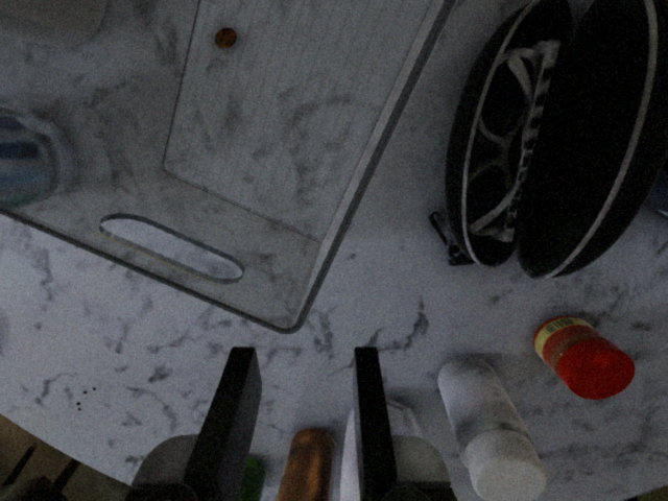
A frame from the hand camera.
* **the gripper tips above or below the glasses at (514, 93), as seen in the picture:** below
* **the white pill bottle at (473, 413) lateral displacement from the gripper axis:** 4.4 inches right
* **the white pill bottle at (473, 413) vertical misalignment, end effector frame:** 5.3 inches down
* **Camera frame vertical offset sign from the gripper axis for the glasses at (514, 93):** up
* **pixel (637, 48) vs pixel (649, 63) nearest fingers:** pixel (649, 63)
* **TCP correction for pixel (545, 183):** 6.3 inches right; 0.5 inches up
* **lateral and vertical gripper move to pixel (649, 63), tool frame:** 5.7 inches right; 3.4 inches up
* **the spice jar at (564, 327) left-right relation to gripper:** right
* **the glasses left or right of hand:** right
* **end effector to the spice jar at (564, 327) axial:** 4.4 inches
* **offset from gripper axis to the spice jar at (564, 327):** 7.6 inches right; 3.7 inches down
